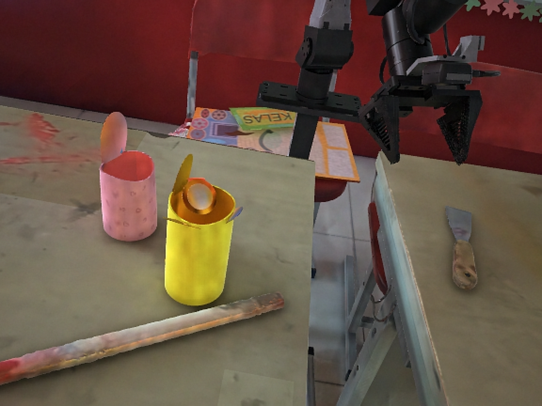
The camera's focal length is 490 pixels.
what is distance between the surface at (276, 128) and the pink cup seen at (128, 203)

97.0 centimeters

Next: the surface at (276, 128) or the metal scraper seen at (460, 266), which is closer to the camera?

the metal scraper seen at (460, 266)

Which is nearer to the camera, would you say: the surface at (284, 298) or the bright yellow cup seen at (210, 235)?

the bright yellow cup seen at (210, 235)

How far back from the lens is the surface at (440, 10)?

56.5 centimeters

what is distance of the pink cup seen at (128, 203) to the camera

55.8 centimeters

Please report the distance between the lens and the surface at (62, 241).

58.2 centimeters

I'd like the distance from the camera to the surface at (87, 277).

54.4 centimeters

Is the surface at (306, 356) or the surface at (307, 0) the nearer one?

the surface at (306, 356)

